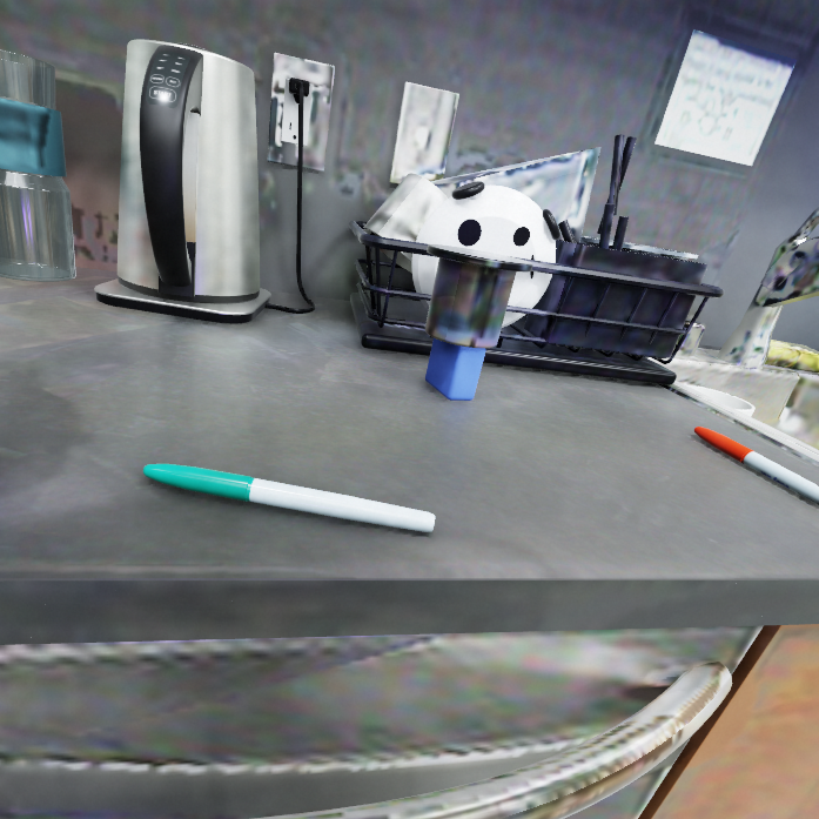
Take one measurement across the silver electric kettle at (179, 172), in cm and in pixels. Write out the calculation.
Physical size ≈ 13.4 cm
Endpoints: (120, 172), (257, 172)
Size in pixels = 257 - 120 = 137 px
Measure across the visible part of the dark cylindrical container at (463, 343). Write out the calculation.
Physical size ≈ 11.7 cm
Endpoints: (453, 400), (481, 251)
Size in pixels = sqrt((481 - 453)^2 + (400 - 251)^2) = 152 px
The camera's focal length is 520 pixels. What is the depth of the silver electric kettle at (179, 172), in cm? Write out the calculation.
Depth = focal length * physical size / size in pixels = 520 * 13.4 / 137 = 50.9 cm
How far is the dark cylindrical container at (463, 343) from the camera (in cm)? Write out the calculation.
Depth = focal length * physical size / size in pixels = 520 * 11.7 / 152 = 40.0 cm
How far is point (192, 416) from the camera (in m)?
0.332
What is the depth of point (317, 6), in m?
0.612
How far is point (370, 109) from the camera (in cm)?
67.0
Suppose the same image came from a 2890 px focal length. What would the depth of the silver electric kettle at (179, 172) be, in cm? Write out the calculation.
Depth = focal length * physical size / size in pixels = 2890 * 13.4 / 137 = 282.7 cm
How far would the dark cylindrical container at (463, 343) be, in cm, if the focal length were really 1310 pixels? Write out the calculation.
Depth = focal length * physical size / size in pixels = 1310 * 11.7 / 152 = 100.8 cm
